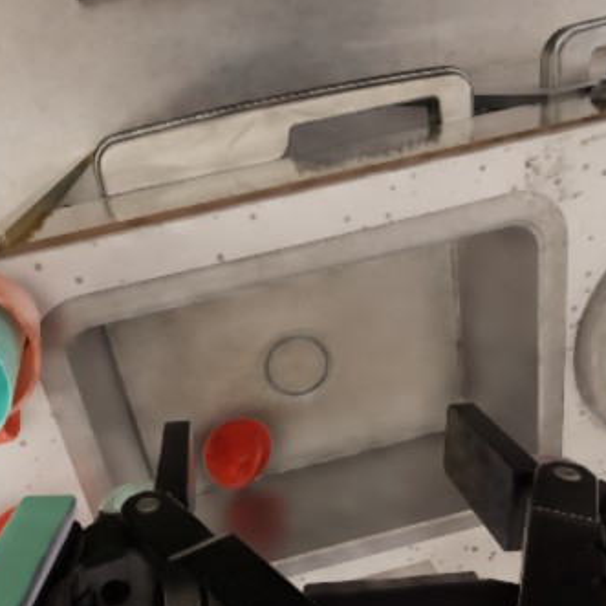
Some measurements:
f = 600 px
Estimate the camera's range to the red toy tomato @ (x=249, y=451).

34.1 centimeters

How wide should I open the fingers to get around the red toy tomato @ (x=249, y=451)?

3.9 centimeters

